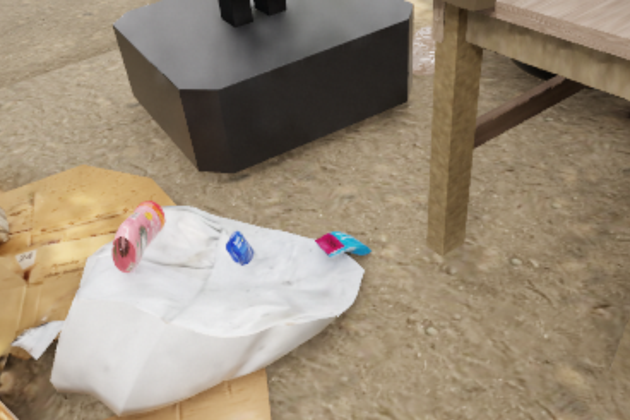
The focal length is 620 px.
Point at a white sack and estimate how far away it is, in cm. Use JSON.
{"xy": [196, 316], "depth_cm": 94.8}
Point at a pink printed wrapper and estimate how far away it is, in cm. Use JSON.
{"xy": [153, 218], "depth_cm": 109.3}
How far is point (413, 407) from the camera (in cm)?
94.2
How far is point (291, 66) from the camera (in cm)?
133.2
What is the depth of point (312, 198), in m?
1.364
